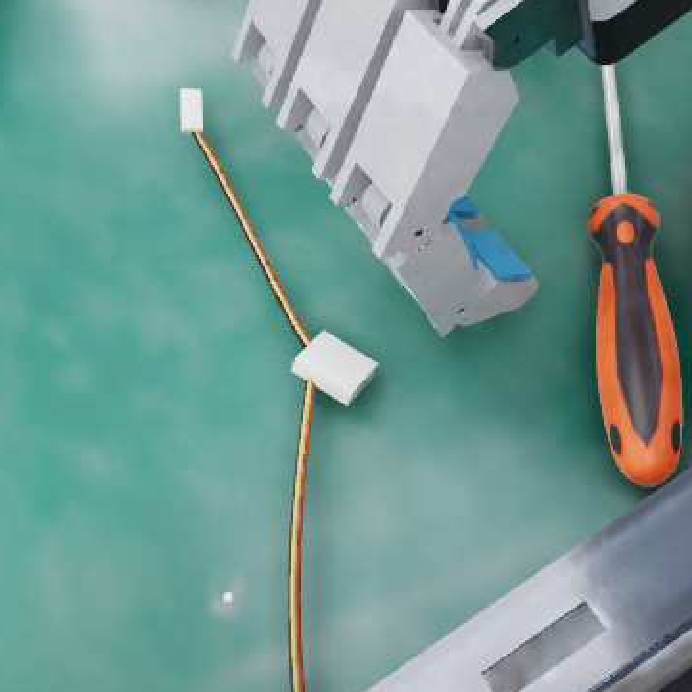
In terms of distance to the camera, between point (535, 46) and the loose cable at (328, 365) the larger belongs to the loose cable at (328, 365).
The estimated depth of point (83, 545) from the camera is 37.4 cm.
From the viewpoint of this photo, point (455, 363) is 37.1 cm away.
As the crow flies, point (662, 117) to point (83, 545) is 28.0 cm.
The loose cable at (328, 365) lies at a distance from point (574, 211) of about 11.6 cm.
The actual distance between point (455, 363) and point (501, 434) is close to 3.4 cm.
Point (535, 46) and point (579, 363) are 14.9 cm apart.
